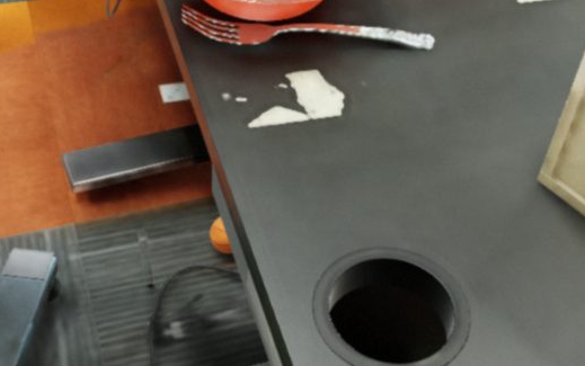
[request] How far back from the lens is the metal utensil located at 407,39? In cm, please. Answer in JSON.
[reply] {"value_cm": 65}
[request] What's the distance to the point at 384,72 from the camera position? In cm, please. Answer in JSON.
[reply] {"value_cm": 63}
[request] Check whether the distance from the camera to the point at 151,106 is below 240 cm. Answer in JSON.
[reply] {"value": true}
[request] How far are the point at 112,77 and the point at 151,106 from each other? In cm, please. Answer in JSON.
[reply] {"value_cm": 11}
[request] Where along the depth axis is the point at 551,221, counting from the camera? In cm, please. Answer in JSON.
[reply] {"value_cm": 54}
[request] depth of the point at 440,139
In cm, please. Answer in JSON.
[reply] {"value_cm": 59}
[request] Quick check: how far is the metal utensil located at 407,39 from the point at 150,357? In cm, please. Answer in JSON.
[reply] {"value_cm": 80}
[request] depth of the point at 112,77
In cm, please. Answer in JSON.
[reply] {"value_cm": 172}
